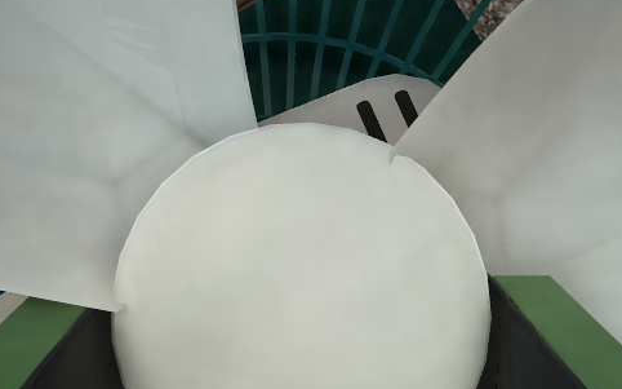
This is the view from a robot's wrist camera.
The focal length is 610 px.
1. The spot at pixel (536, 233): less than 140 mm from camera? True or false?
true
2. What distance is there between the spot at pixel (125, 73) and the spot at pixel (537, 206), in mm?
66 mm
3. Distance of the spot at pixel (537, 206) from the lens, in mm?
91 mm
4. Please tell me whether the spot at pixel (551, 25) or the spot at pixel (125, 73) is farther from the camera.
the spot at pixel (125, 73)
5. Calculate the distance from the spot at pixel (551, 25) to the spot at pixel (536, 233). I need it in mm.
33 mm
6. What is the distance between the camera and the spot at pixel (278, 356), in mm?
61 mm
7. depth of the spot at pixel (32, 219)
I need it in mm.
76 mm
8. Please tell me the depth of the spot at pixel (163, 198) as seen from the camera. I need it in mm.
65 mm
